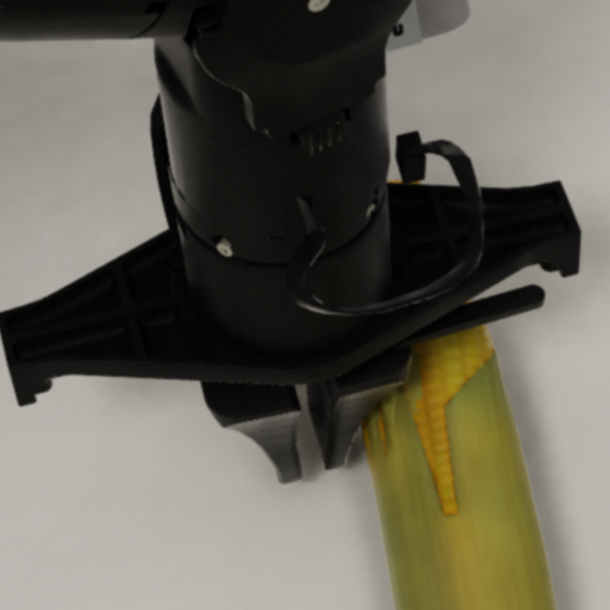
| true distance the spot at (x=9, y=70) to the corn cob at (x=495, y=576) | 27 cm |
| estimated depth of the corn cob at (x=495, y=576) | 69 cm |
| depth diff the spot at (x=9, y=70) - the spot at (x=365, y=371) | 15 cm |
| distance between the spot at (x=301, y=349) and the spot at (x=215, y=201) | 6 cm |
